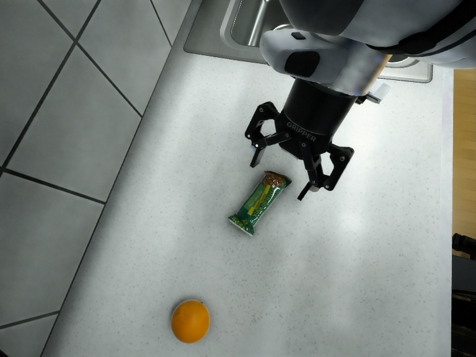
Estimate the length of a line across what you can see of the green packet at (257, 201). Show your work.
Physical span ≈ 12.7 cm
Edges: (239, 228), (278, 174)
Apparent span = √((278 - 239)² + (228 - 174)²) = 67 px
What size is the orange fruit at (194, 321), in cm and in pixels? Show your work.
Physical span ≈ 5.9 cm
Edges: (171, 321), (210, 321)
Apparent span = 210 - 171 = 39 px
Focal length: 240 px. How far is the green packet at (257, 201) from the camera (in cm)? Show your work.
Depth = focal length · physical span / apparent span = 240 · 12.7 / 67 = 45.5 cm
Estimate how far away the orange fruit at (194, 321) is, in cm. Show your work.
Depth = focal length · physical span / apparent span = 240 · 5.9 / 39 = 36.3 cm
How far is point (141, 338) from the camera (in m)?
0.402
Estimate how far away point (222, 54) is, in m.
0.567
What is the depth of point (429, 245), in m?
0.400
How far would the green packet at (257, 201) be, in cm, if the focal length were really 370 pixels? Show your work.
Depth = focal length · physical span / apparent span = 370 · 12.7 / 67 = 70.1 cm
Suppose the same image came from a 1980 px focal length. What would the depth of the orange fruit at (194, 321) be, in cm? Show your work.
Depth = focal length · physical span / apparent span = 1980 · 5.9 / 39 = 299.5 cm
